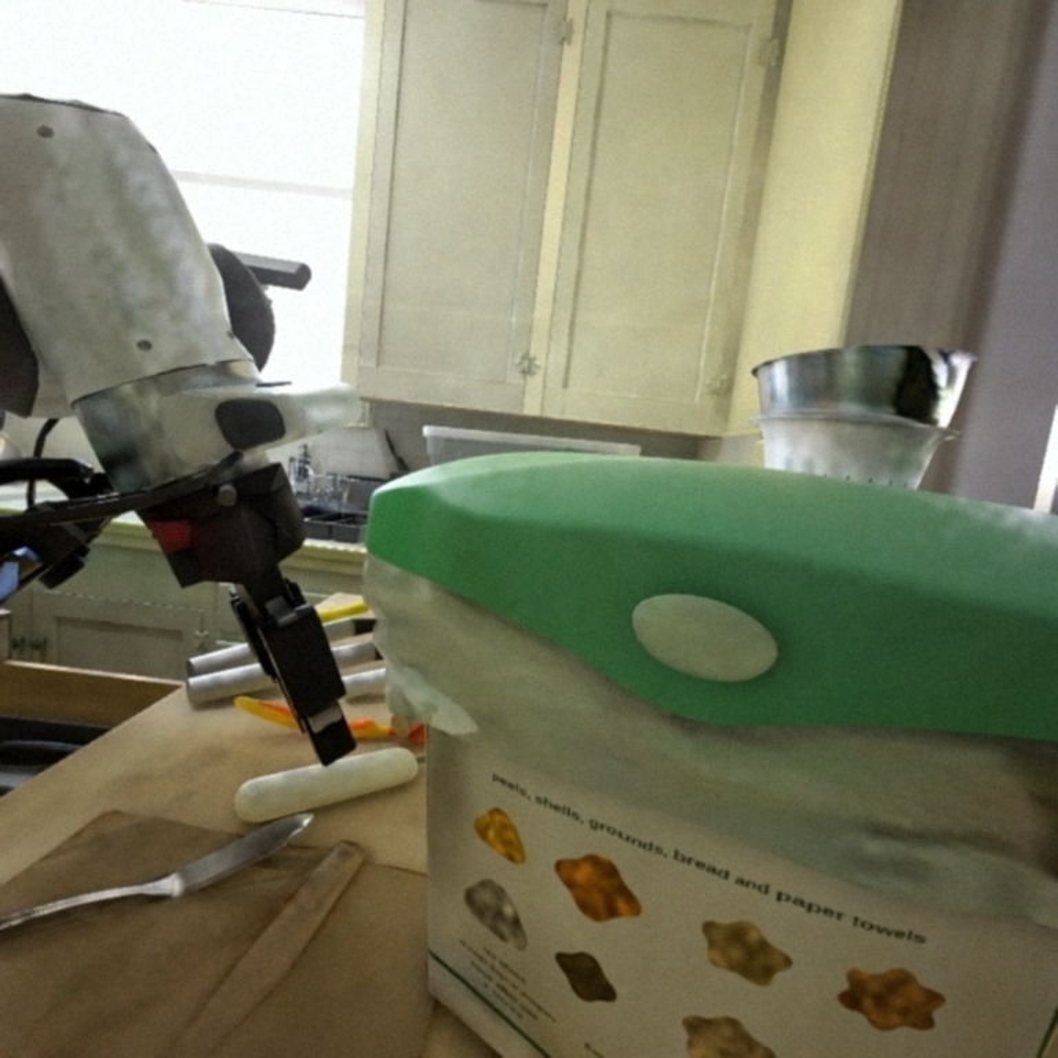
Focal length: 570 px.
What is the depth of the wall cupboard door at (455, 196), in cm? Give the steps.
Actual size ≈ 41.1 cm
Edges: (371, 187), (545, 207)
Size in pixels = sqrt((545 - 371)^2 + (207 - 187)^2) = 175 px
Depth = focal length * actual size / size in pixels = 570 * 41.1 / 175 = 133.9 cm
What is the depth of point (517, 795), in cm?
18.7
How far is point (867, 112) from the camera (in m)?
0.866
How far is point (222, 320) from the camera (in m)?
0.295
